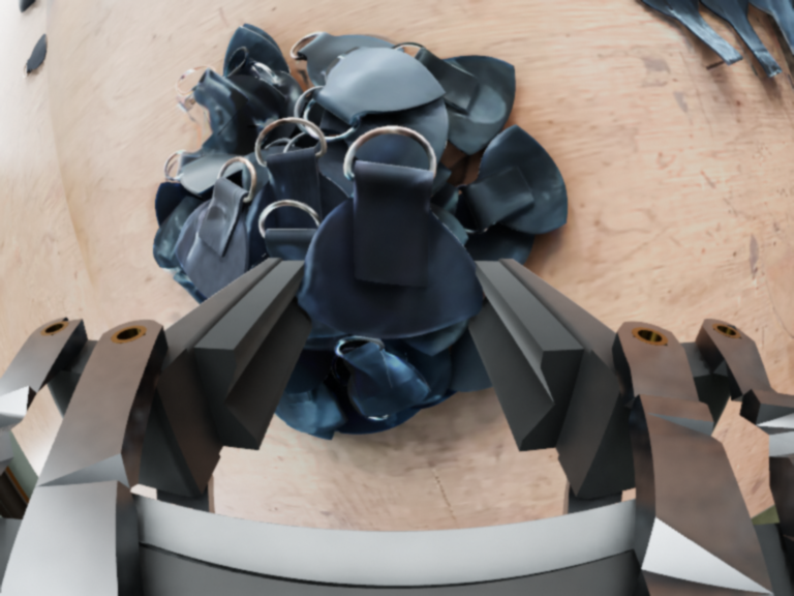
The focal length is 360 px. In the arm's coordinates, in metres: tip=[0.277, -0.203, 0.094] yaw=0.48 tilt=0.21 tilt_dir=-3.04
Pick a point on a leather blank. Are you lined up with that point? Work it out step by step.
Leather blank: pixel (692, 23)
Spot straight below the gripper: (411, 265)
Gap right in the picture ≈ 0.153 m
Gap up in the picture ≈ 0.145 m
Picture right, in the arm's axes = (cos(yaw), sin(yaw)) = (cos(0.48), sin(0.48)) = (0.887, 0.462)
Picture up, in the arm's axes = (-sin(yaw), cos(yaw)) = (-0.462, 0.887)
Move = gap right × picture right + gap up × picture up = 0.153 × (0.887, 0.462) + 0.145 × (-0.462, 0.887) = (0.069, 0.199) m
New position = tip + move = (0.277, -0.203) + (0.069, 0.199) = (0.346, -0.004) m
Distance to move = √(0.069² + 0.199²) = 0.211 m
Lined up (within 0.02 m)? 0.211 ≥ 0.02, so no
